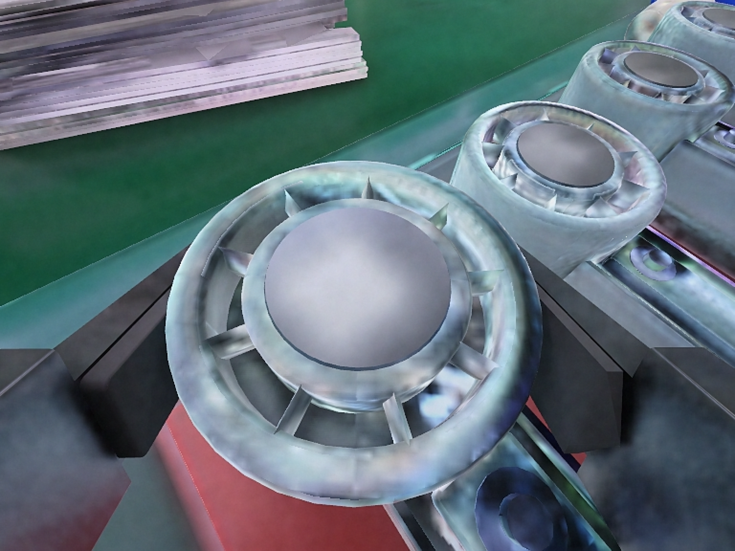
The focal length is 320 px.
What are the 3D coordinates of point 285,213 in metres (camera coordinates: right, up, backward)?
(-0.016, 0.012, -0.065)

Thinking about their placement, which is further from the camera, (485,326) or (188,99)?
(188,99)

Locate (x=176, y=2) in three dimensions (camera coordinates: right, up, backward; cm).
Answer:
(-11.7, 16.7, -19.7)

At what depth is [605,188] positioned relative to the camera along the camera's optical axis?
0.301 feet

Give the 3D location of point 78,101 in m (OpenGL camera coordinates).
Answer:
(-0.171, 0.103, -0.191)

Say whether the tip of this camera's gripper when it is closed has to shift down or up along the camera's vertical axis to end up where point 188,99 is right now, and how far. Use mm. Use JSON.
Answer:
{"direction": "up", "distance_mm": 117}

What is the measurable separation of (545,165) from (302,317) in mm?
87

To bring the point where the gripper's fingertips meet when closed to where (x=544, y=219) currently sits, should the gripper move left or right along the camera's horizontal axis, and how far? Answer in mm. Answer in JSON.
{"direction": "right", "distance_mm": 49}

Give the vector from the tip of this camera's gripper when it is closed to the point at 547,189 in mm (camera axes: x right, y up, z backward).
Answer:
(53, 23, -14)

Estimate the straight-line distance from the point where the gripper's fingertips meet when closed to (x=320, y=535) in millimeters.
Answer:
84

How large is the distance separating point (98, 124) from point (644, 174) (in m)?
0.286

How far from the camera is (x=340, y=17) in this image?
25.2 centimetres

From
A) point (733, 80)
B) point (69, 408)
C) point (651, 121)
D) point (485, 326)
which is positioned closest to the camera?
point (69, 408)

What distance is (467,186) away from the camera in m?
0.100

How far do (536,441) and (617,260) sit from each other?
0.070m

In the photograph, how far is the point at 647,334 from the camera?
3.58 inches

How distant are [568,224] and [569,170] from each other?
2.0 centimetres

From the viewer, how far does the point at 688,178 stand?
0.447ft

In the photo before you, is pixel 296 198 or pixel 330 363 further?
pixel 296 198

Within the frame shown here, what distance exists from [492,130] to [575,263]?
2.07 inches

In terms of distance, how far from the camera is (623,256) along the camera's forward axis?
0.314ft

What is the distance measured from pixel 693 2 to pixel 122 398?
0.305m

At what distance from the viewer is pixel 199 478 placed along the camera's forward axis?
0.104m

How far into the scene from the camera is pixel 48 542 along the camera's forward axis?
0.107 ft

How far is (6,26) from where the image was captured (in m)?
0.165

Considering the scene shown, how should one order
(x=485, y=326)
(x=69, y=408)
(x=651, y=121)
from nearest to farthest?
(x=69, y=408) < (x=485, y=326) < (x=651, y=121)

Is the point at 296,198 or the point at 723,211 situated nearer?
the point at 296,198
